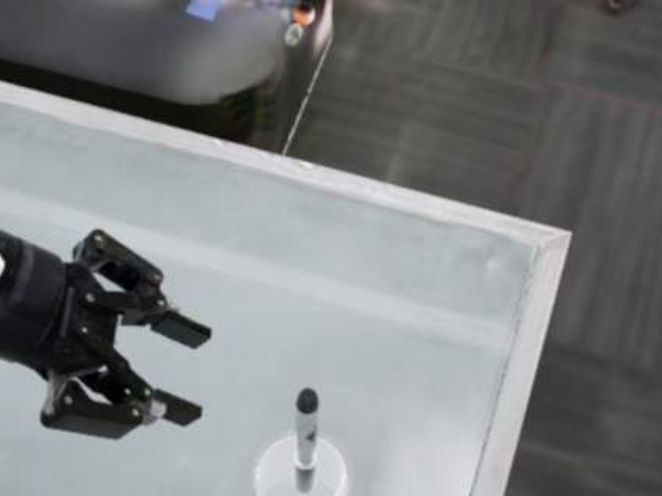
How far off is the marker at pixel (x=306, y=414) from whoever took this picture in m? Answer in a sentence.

The range from the camera to the marker at pixel (x=306, y=414) is 0.97 m.

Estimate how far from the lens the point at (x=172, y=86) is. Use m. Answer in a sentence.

The point at (x=172, y=86) lies at roughly 2.37 m from the camera.

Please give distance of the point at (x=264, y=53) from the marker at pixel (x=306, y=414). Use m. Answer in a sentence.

In the real scene, the point at (x=264, y=53) and the marker at pixel (x=306, y=414) are separated by 1.53 m, point to point.

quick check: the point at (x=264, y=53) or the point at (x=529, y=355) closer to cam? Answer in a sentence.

From the camera's viewpoint, the closer of the point at (x=264, y=53) and the point at (x=529, y=355) is the point at (x=529, y=355).

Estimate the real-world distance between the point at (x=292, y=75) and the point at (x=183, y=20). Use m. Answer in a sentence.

The direct distance between the point at (x=292, y=75) and the point at (x=183, y=20) works out to 0.26 m.

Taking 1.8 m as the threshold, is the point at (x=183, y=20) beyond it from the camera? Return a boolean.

true

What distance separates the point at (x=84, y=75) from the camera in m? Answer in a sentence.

Seen from the camera, the point at (x=84, y=75) lies at a depth of 2.40 m.

